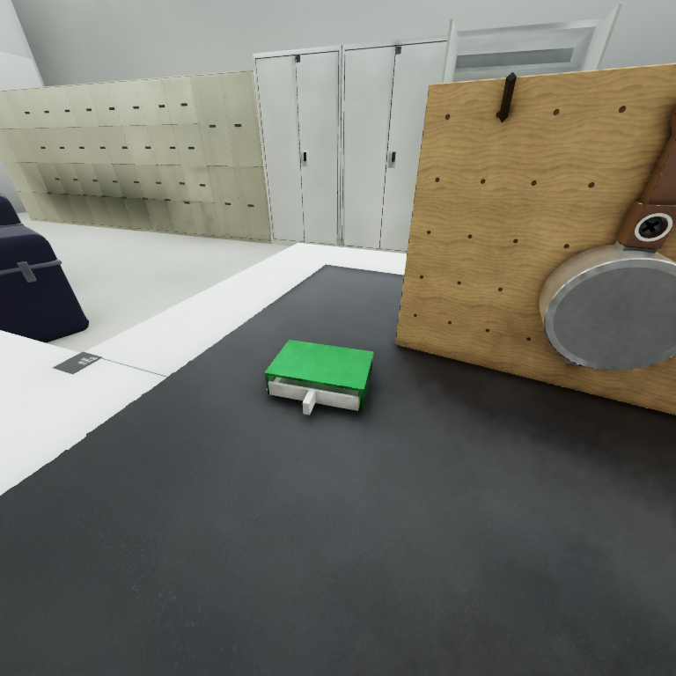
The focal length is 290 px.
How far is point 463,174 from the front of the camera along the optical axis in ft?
1.098

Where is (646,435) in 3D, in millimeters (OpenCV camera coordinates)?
(346, 109, 329)

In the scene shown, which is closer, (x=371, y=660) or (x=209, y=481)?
(x=371, y=660)

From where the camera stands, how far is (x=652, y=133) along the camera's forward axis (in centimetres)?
26.0

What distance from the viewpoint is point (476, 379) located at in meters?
0.409

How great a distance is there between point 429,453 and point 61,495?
1.140ft

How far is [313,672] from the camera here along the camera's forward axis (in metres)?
0.174

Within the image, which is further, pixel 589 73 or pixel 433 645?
pixel 589 73

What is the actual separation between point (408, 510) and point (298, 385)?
0.193 meters

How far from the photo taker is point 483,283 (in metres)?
0.379

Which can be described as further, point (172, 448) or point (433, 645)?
point (172, 448)

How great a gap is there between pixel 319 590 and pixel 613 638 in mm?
191

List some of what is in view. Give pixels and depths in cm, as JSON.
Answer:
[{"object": "pegboard", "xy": [536, 193], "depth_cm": 31.4}, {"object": "saucepan", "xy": [620, 329], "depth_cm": 28.7}]

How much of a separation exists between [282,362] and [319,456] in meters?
0.130

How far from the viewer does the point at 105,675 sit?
17.3 centimetres

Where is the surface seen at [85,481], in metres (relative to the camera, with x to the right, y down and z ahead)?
(-0.237, 0.135, 0.275)

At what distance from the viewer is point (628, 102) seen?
25.8cm

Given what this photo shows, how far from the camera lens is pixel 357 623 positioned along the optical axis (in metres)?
0.193
